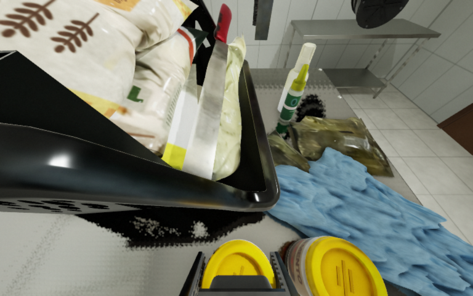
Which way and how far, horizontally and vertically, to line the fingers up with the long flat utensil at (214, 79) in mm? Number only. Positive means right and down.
[-31, -191]
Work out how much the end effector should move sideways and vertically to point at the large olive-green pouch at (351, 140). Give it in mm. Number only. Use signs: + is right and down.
[195, -116]
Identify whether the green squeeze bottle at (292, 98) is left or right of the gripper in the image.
right
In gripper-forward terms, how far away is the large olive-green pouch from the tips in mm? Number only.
115
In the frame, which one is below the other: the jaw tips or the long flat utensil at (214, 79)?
the jaw tips
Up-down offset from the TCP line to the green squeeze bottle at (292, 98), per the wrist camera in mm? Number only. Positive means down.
-187
